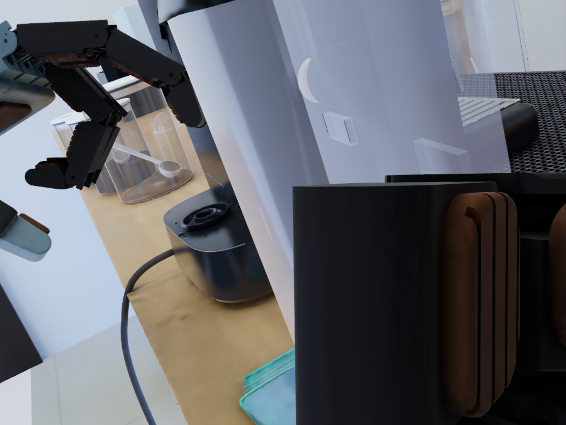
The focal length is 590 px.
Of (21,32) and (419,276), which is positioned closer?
(419,276)

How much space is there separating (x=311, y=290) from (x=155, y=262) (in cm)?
52.5

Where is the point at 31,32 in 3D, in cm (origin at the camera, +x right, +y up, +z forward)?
(-14.1, 10.1, 33.0)

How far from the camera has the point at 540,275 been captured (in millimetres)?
61

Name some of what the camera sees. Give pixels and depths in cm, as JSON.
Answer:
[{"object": "black power cord", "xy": [124, 340], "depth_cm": 56.0}]

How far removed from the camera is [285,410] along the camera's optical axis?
1.062 ft

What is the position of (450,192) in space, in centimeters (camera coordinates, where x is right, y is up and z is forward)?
(1.3, 0.2, 4.5)

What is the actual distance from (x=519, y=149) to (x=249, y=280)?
29.8 cm

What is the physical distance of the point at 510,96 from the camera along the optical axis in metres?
0.72

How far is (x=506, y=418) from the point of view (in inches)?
2.64

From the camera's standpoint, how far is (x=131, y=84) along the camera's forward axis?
795 millimetres

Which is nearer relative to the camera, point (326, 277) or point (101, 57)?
point (326, 277)

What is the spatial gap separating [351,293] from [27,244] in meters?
0.31

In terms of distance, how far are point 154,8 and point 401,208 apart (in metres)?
0.51

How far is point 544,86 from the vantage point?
0.72m

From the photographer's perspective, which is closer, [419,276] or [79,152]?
[419,276]

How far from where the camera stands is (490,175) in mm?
63

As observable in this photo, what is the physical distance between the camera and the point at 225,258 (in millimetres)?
444
